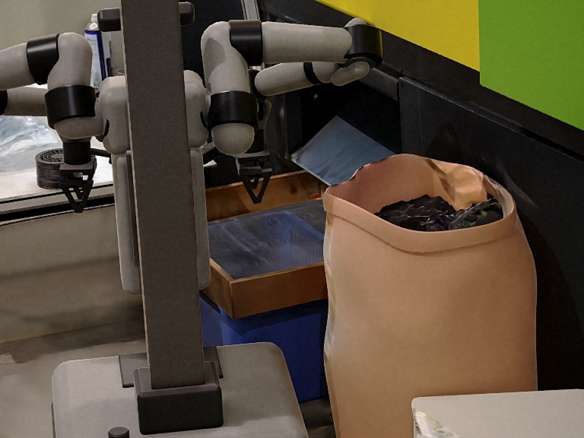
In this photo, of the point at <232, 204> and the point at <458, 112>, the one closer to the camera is the point at <458, 112>.
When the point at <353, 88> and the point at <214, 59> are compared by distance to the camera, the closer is the point at <214, 59>.
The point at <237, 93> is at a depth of 14.4 feet.
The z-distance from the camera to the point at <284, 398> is 15.0 feet.
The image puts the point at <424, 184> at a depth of 15.2 feet.
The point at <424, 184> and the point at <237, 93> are 1.5 feet apart.
